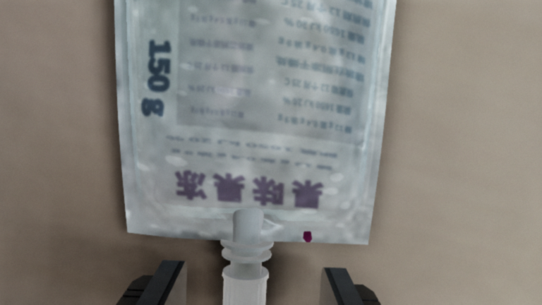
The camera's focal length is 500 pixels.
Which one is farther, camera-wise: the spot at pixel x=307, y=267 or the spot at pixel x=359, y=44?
the spot at pixel x=307, y=267
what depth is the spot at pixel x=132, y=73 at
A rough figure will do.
15 centimetres
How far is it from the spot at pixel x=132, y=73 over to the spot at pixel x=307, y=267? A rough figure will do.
8 centimetres
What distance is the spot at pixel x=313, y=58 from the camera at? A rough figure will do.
14 centimetres
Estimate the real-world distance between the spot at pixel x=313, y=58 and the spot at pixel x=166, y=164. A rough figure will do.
5 centimetres
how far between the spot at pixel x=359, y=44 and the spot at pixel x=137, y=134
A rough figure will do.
7 centimetres
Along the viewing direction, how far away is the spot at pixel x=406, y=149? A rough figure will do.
17 centimetres
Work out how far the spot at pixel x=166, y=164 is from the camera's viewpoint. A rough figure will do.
15 centimetres
